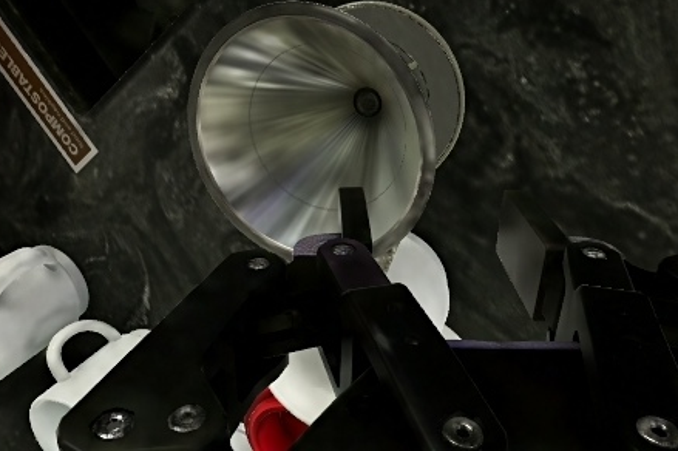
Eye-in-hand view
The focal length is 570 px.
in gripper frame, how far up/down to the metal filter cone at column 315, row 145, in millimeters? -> 16 mm down.
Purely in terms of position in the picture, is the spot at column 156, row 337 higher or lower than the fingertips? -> Lower.
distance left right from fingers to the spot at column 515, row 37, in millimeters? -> 52 mm to the right.
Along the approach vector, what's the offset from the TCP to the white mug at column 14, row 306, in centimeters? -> ~17.4 cm.
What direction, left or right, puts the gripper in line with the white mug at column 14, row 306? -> Left.
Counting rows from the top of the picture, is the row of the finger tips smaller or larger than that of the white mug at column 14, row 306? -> Smaller.
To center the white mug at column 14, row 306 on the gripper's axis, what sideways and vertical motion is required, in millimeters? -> 254 mm to the left, 157 mm down.
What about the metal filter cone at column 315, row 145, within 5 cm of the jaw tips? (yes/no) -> No.
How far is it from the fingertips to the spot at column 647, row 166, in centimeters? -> ~13.9 cm.
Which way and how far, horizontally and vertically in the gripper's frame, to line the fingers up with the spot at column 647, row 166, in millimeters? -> 110 mm to the right, 15 mm down.
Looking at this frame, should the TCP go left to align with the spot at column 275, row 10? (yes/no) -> Yes.
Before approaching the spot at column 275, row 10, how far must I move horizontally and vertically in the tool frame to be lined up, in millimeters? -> 52 mm to the left, 53 mm up.
